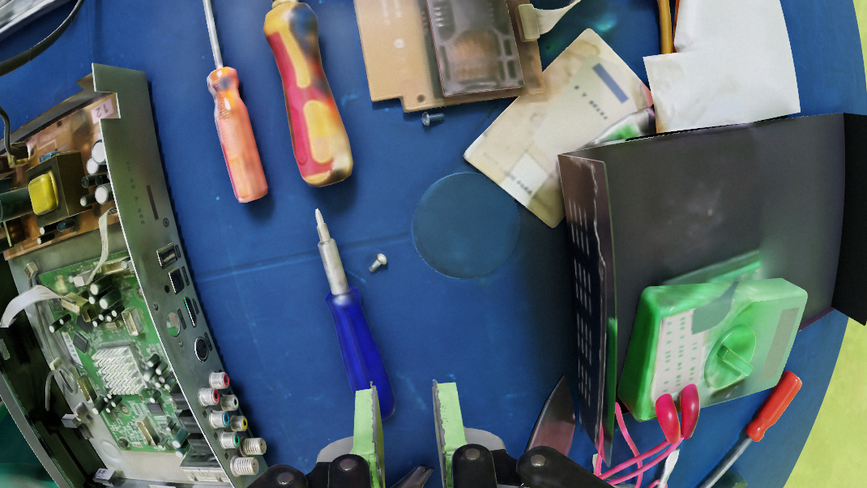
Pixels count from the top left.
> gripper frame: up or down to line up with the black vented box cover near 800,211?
up
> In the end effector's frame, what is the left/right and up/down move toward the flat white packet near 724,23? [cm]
right: 15.6 centimetres; up: 17.1 centimetres
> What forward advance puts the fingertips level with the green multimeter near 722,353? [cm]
0.6 centimetres
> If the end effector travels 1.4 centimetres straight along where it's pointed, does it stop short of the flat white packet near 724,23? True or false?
true
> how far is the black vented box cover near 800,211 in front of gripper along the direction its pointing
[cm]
3.8 centimetres
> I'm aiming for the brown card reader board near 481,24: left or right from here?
right
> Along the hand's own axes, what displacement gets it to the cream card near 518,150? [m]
right: 0.049 metres; up: 0.095 metres; forward: 0.044 metres
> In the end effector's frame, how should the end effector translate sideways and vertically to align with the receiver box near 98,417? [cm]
left: 20.8 centimetres; down: 6.3 centimetres
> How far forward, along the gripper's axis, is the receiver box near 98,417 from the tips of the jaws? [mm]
44 millimetres
